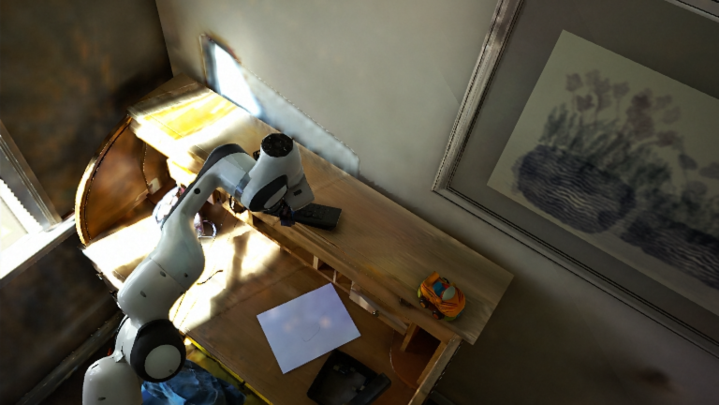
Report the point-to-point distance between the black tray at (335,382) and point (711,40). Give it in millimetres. 1301 mm
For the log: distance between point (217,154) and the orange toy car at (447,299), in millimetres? 651 mm
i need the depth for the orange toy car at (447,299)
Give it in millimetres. 1287 mm
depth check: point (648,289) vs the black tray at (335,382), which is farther The black tray at (335,382)
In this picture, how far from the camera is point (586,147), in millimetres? 1056 mm
